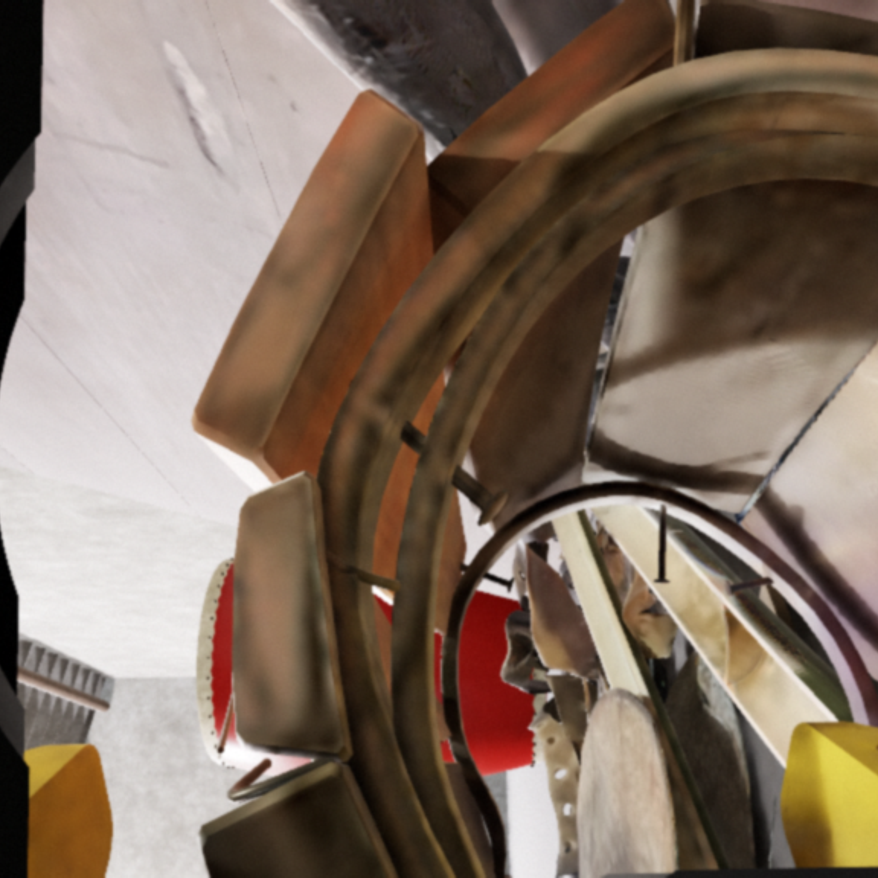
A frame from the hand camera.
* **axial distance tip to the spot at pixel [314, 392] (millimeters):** 17
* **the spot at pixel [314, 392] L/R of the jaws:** left
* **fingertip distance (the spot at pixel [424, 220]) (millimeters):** 65
